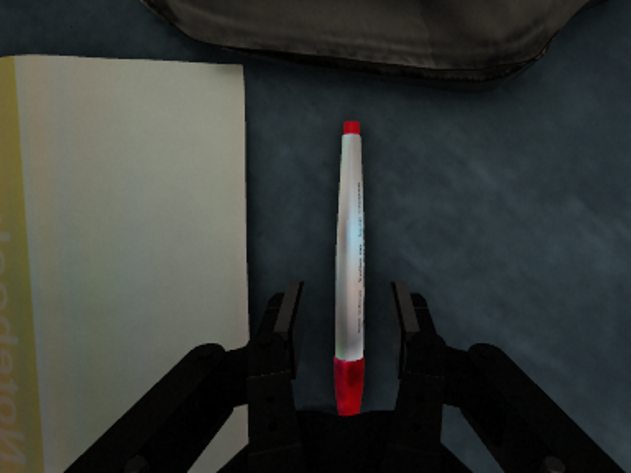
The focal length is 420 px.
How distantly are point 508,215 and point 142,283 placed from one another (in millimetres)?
182

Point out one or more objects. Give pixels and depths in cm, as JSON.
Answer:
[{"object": "white marker", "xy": [350, 258], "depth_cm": 19.6}]

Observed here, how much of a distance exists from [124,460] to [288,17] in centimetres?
16.7

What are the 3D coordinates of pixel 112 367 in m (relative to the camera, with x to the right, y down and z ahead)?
(-0.097, 0.063, 0.212)

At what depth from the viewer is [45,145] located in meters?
0.203

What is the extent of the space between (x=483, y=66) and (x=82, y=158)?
0.183 m

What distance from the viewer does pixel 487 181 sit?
201 mm

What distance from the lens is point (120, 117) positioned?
20.6 centimetres

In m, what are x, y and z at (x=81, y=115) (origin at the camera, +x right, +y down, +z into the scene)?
(-0.107, -0.056, 0.204)

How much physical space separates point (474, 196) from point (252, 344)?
0.423 ft

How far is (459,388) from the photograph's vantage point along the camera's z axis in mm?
132

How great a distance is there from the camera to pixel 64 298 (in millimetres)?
209

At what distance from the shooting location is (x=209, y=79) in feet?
0.683

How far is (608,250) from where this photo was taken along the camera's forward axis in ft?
0.649

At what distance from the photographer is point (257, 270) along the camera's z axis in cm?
21.6

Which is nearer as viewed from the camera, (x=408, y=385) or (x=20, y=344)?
(x=408, y=385)

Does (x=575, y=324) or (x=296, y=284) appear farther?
(x=575, y=324)

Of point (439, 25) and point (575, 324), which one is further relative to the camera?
point (575, 324)
